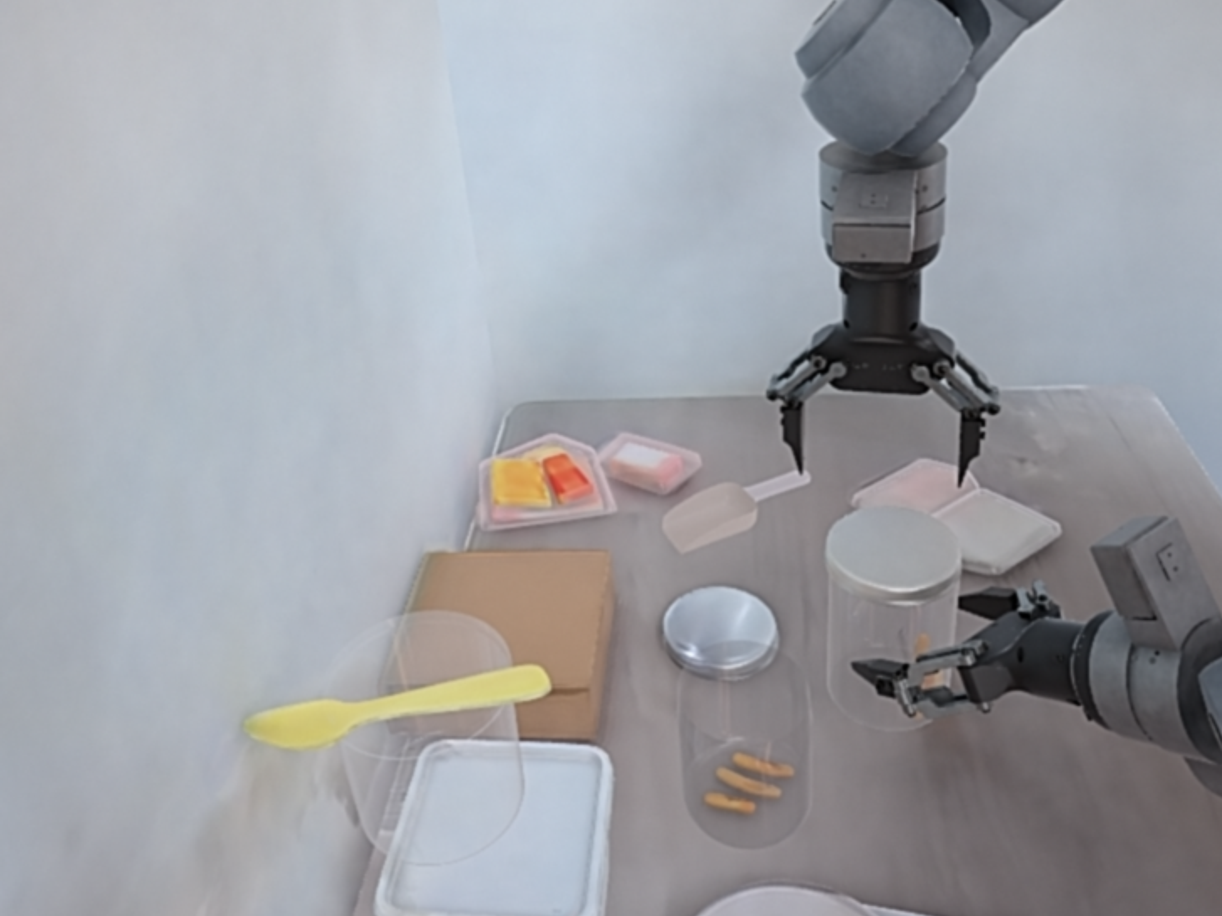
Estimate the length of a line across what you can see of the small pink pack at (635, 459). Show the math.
Actual span ≈ 9.3 cm
Opposite edges: (603, 449), (688, 477)
Span in the image = √((688 − 603)² + (477 − 449)²) = 89 px
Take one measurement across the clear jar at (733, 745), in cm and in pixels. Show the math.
Actual span ≈ 8.6 cm
Opposite edges: (679, 745), (811, 745)
Span in the image = 811 − 679 = 132 px
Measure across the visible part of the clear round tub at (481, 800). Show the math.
Actual span ≈ 9.8 cm
Opposite edges: (356, 808), (522, 772)
Span in the image = √((522 − 356)² + (808 − 772)²) = 170 px
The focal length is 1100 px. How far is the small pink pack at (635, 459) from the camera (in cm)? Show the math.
Depth = focal length × actual span / span in the image = 1100 × 9.3 / 89 = 114.9 cm
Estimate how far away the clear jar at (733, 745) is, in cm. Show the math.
Depth = focal length × actual span / span in the image = 1100 × 8.6 / 132 = 71.7 cm
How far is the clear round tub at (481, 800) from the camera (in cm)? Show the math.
Depth = focal length × actual span / span in the image = 1100 × 9.8 / 170 = 63.4 cm
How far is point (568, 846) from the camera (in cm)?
64.0
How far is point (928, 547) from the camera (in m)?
0.769
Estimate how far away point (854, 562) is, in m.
0.762
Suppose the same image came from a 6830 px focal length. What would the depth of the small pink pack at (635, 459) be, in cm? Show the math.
Depth = focal length × actual span / span in the image = 6830 × 9.3 / 89 = 713.7 cm
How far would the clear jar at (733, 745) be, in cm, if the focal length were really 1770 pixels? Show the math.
Depth = focal length × actual span / span in the image = 1770 × 8.6 / 132 = 115.3 cm
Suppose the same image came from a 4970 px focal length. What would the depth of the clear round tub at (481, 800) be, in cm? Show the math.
Depth = focal length × actual span / span in the image = 4970 × 9.8 / 170 = 286.5 cm
